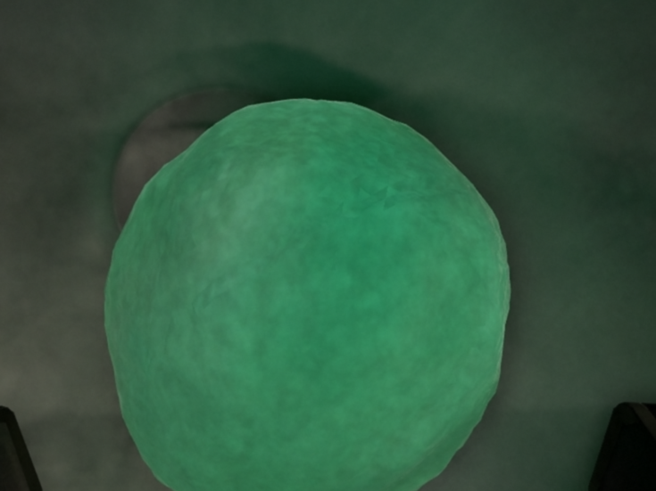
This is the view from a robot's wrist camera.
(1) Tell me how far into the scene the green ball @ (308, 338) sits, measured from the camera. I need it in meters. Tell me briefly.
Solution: About 0.062m from the camera.
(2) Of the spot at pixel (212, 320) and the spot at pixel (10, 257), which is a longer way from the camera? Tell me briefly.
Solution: I think the spot at pixel (10, 257).
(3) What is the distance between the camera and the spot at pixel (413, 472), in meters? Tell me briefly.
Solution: Estimated at 0.077m.
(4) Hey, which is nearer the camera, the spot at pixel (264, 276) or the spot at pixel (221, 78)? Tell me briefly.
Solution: The spot at pixel (264, 276) is closest.
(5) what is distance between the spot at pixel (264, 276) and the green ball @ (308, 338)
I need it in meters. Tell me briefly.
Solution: roughly 0.009m
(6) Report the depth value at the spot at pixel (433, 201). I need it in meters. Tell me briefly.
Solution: 0.069m or so.
